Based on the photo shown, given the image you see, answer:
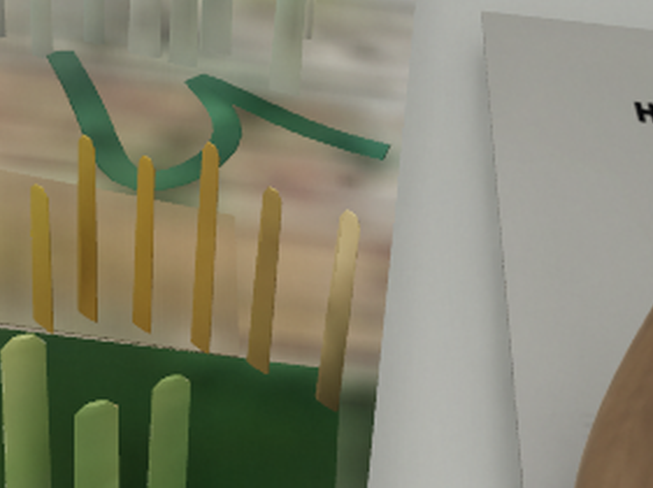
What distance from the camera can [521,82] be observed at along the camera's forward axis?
341mm

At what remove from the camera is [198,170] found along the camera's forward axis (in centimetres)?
30.6

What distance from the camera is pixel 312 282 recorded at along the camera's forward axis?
11.02 inches

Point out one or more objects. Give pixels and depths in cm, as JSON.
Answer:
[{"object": "colourful board", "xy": [12, 372], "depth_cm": 19.7}]

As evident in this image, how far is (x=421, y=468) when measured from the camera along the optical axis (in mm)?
251

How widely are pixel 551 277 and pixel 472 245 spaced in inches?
1.37

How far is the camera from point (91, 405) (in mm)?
196

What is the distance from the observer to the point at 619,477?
0.201 metres

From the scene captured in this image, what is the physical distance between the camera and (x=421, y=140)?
13.41 inches

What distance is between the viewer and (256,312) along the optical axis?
251 mm

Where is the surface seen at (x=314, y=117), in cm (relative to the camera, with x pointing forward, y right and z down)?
(33.1, -0.3, -2.9)

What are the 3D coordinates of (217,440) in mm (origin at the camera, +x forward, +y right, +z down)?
(241, -18, 33)

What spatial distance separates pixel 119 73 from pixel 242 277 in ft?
0.267
